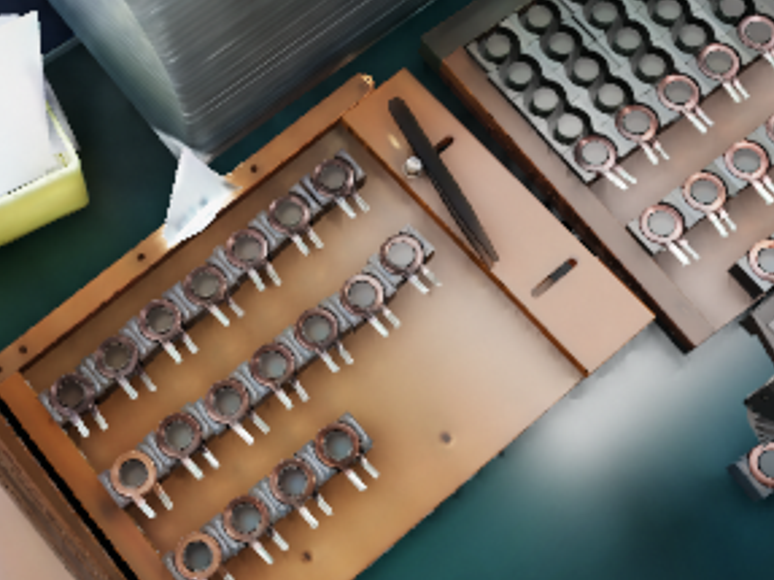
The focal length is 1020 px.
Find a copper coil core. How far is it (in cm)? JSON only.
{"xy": [265, 373], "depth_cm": 57.2}
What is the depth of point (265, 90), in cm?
61.8
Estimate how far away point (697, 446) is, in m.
0.573
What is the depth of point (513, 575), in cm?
55.9
